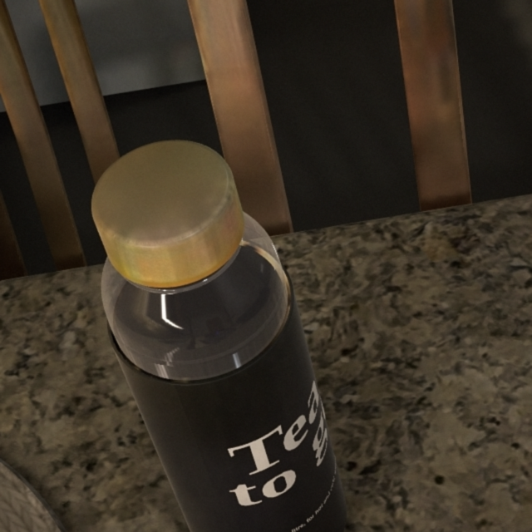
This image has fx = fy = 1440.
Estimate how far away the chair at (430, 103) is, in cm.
96.9
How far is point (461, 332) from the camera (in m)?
0.716
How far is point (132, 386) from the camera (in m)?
0.544
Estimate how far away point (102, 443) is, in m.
0.711
